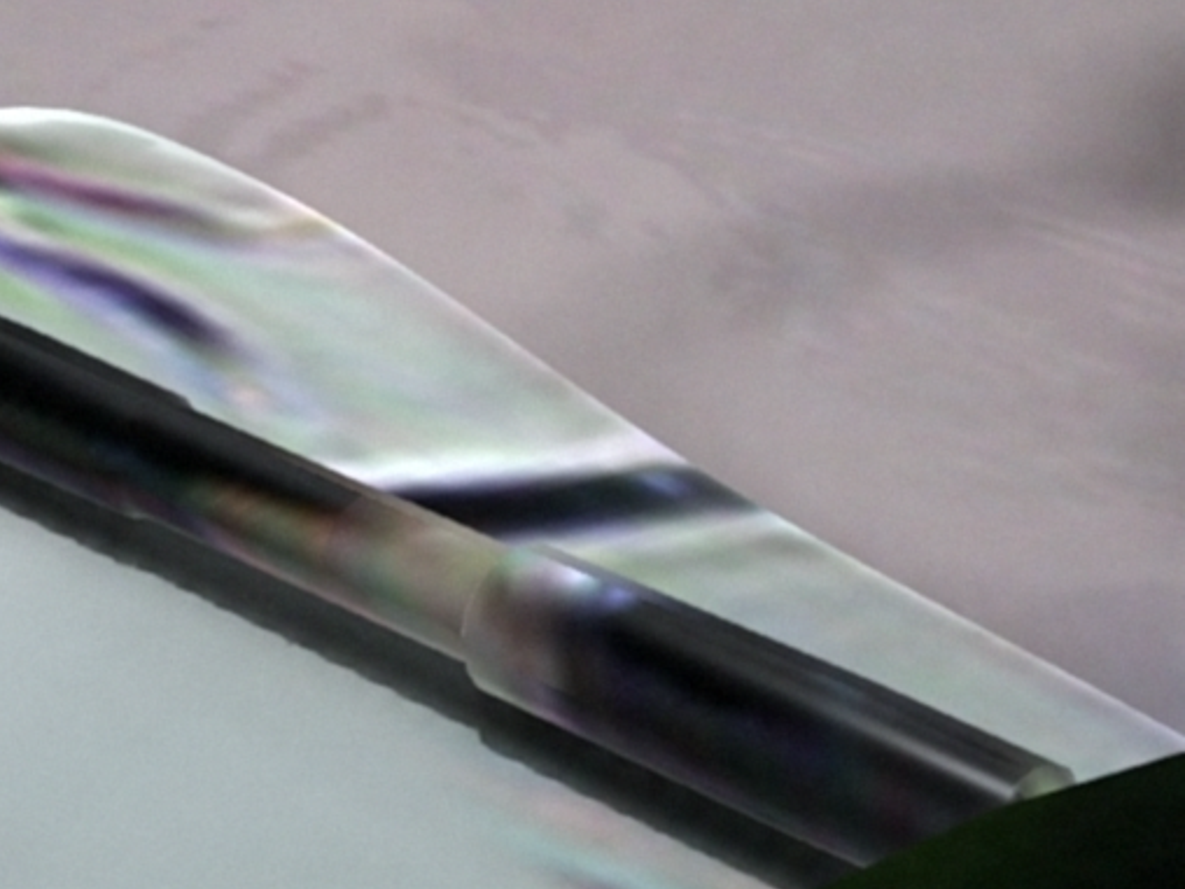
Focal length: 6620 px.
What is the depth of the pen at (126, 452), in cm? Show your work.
Actual size: about 1.1 cm
Opposite edges: (104, 505), (157, 385)
Apparent size = sqrt((157 - 104)^2 + (505 - 385)^2) = 131 px
Depth = focal length * actual size / apparent size = 6620 * 1.1 / 131 = 55.6 cm
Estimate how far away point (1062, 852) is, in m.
0.29
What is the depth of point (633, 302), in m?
0.61
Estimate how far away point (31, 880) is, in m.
0.50
